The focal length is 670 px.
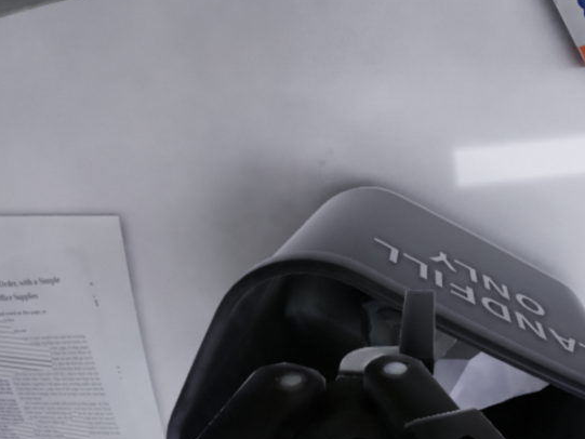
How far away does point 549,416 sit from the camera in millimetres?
346

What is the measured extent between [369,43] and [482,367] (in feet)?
0.61

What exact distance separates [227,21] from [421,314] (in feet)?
0.88

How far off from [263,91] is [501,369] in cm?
20.2

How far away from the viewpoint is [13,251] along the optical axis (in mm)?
446

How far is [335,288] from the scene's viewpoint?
398 millimetres

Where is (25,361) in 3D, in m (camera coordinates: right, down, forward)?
(-0.205, 0.106, 0.474)

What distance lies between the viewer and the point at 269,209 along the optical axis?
395 mm

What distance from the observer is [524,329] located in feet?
0.82

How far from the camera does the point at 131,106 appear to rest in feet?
1.30

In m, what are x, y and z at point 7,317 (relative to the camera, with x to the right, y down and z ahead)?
(-0.215, 0.072, 0.465)

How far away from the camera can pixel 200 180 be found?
400 millimetres

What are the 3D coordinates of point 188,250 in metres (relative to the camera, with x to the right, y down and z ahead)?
(-0.065, 0.019, 0.415)

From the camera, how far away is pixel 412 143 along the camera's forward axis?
0.36m

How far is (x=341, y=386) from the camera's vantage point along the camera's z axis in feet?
0.41
